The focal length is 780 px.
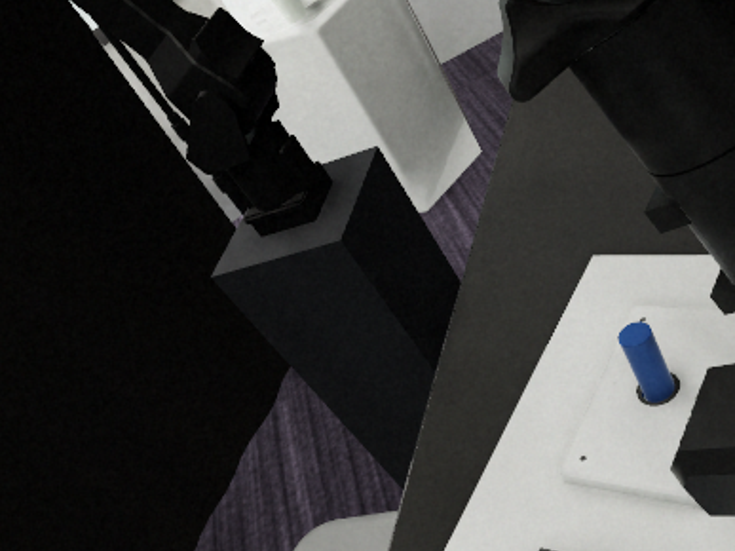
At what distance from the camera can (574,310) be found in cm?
44.8

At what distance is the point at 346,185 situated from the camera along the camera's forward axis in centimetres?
74.1

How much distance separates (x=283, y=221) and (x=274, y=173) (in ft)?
0.15

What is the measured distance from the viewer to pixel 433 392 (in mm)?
472

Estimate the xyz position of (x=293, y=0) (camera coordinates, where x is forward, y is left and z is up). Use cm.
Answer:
(187.9, 15.2, 61.0)

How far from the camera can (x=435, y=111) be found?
2.11 meters

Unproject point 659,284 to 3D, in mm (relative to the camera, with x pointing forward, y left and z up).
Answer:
(427, -167, -4)

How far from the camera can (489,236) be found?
56.2cm

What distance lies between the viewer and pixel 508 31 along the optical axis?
0.23 m

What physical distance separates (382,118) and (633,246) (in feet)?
5.21

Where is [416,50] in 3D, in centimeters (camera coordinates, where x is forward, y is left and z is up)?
(204.6, -13.5, 56.5)

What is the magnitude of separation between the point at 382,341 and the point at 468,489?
35.1cm

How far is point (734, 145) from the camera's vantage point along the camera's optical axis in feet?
0.69

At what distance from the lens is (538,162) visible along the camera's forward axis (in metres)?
0.60

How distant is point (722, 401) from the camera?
220 millimetres

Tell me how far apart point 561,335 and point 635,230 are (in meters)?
0.10
